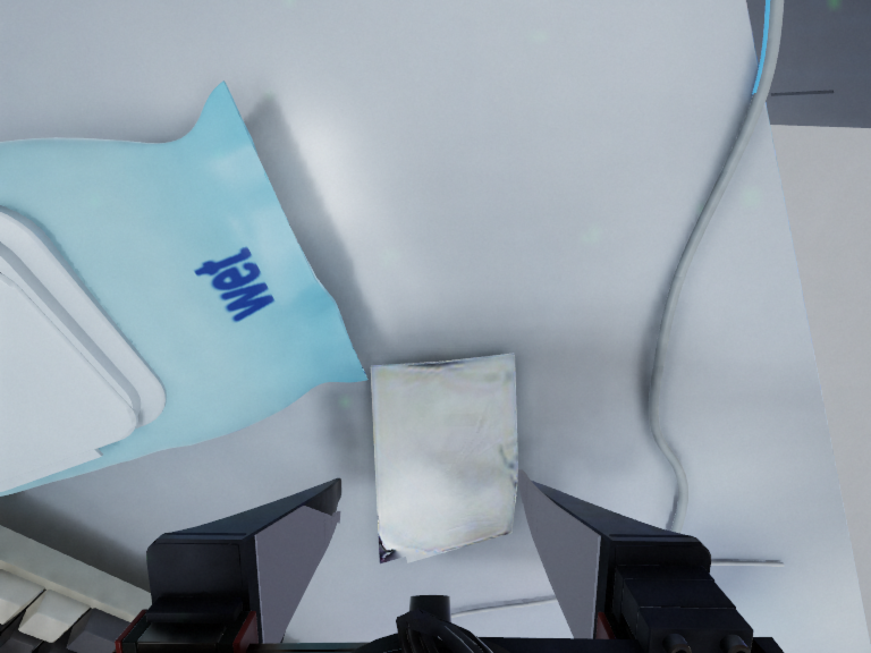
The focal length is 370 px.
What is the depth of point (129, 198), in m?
0.111
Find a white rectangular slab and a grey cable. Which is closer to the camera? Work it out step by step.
White rectangular slab: pixel (473, 435), depth ≈ 18.5 cm
Grey cable: pixel (757, 100), depth ≈ 13.5 cm
Depths: 13.5 < 18.5
Closer: grey cable
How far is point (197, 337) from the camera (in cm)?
12.7
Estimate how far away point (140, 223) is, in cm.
11.3
